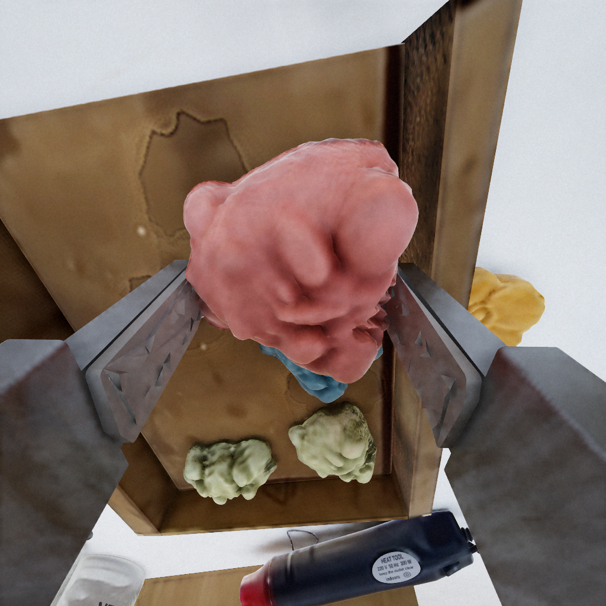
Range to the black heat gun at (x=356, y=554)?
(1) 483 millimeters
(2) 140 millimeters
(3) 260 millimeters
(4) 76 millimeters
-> (3)
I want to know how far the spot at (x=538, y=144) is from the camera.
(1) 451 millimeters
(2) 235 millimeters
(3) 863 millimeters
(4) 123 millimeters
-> (4)
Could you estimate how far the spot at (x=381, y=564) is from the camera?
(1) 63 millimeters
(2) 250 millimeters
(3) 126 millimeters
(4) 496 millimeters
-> (2)
